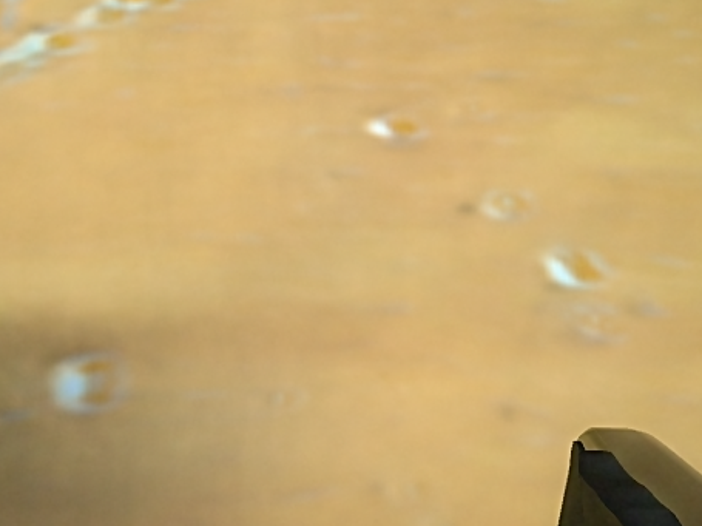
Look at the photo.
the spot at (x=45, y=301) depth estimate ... 164 millimetres
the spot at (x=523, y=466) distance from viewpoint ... 161 millimetres
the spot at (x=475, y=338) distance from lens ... 166 millimetres
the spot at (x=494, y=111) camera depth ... 177 millimetres
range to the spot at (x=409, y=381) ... 163 millimetres
